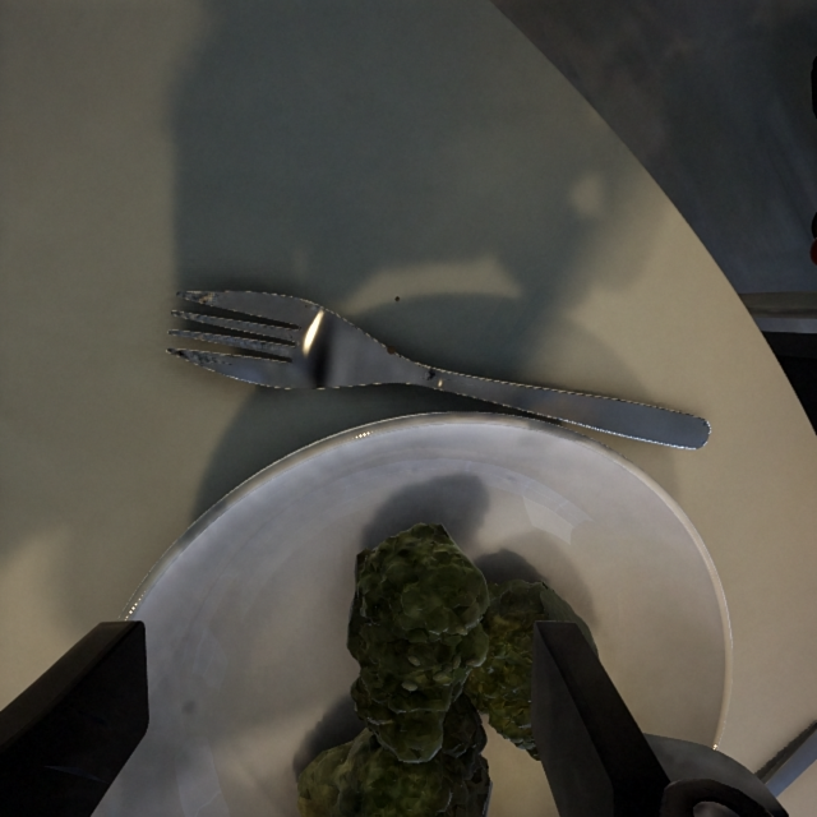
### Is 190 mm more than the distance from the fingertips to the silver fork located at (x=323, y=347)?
yes

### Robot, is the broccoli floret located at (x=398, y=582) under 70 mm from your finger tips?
yes

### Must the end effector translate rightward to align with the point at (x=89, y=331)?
no

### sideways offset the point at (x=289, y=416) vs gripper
From here, 27 mm to the left.

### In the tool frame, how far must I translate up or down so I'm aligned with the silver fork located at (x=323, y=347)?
It's 56 mm up in the gripper's frame.

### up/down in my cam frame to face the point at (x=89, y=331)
In the picture, up.

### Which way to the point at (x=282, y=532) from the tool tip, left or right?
Should be left.

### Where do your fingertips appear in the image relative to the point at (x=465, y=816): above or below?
The fingertips appear above the point at (x=465, y=816) in the image.

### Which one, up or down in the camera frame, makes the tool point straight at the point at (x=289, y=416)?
Move up in the image.

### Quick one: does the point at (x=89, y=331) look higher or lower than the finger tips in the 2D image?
The point at (x=89, y=331) is higher in the 2D image.

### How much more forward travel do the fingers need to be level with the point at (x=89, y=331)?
65 mm in the pointing direction.

